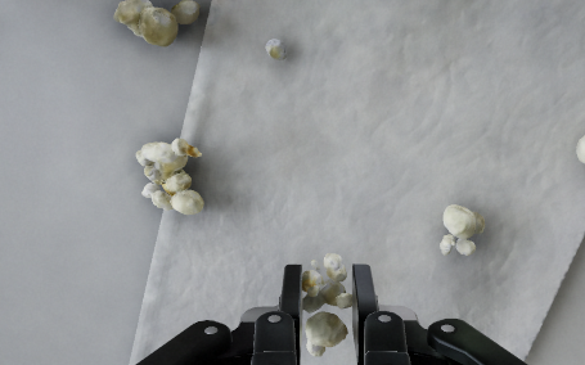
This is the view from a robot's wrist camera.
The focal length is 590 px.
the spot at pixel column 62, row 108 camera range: 24.5 centimeters.
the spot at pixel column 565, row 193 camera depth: 24.7 centimeters.
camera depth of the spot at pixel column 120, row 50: 23.7 centimeters.
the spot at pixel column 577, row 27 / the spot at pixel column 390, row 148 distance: 8.7 centimeters.
